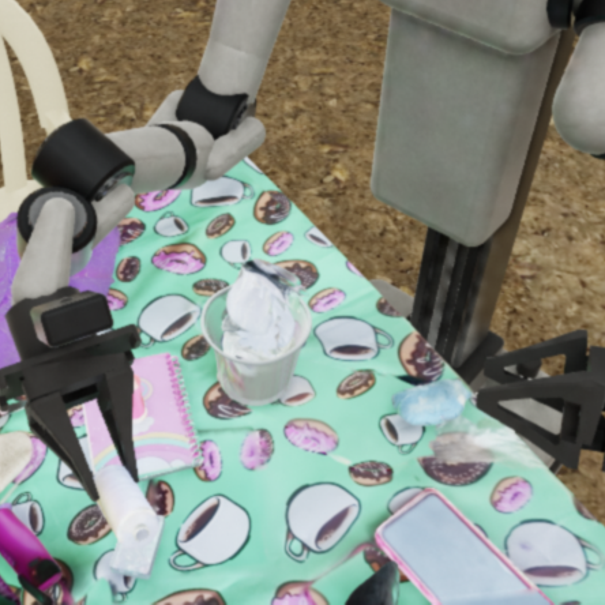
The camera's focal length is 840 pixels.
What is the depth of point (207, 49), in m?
0.89
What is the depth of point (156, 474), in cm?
82.8
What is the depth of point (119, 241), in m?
1.06
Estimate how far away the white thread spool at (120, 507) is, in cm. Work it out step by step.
Actual size ≈ 2.9 cm
Edge pixels: (105, 517), (143, 494)
Size in pixels = √((143 − 105)² + (517 − 494)²) = 44 px
Depth = focal length × actual size ÷ size in pixels = 840 × 2.9 ÷ 44 = 55.4 cm
